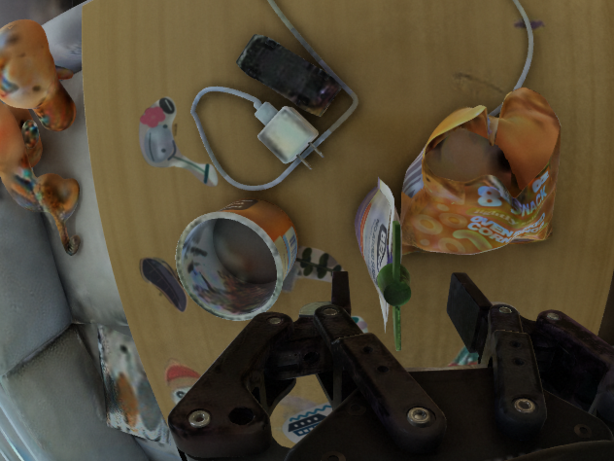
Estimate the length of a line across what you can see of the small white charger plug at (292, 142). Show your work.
Real span ≈ 3.4 cm
Edge pixels: (278, 157), (311, 124)
Apparent span = sqrt((311 - 278)^2 + (157 - 124)^2) = 47 px
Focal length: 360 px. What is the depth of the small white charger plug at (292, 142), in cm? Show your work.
Distance from the camera = focal length * real span / apparent span = 360 * 3.4 / 47 = 26.0 cm
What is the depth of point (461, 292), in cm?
15.0
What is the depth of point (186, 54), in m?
0.249
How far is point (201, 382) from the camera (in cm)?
8.5
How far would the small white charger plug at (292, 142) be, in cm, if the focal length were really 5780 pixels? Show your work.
Distance from the camera = focal length * real span / apparent span = 5780 * 3.4 / 47 = 418.1 cm
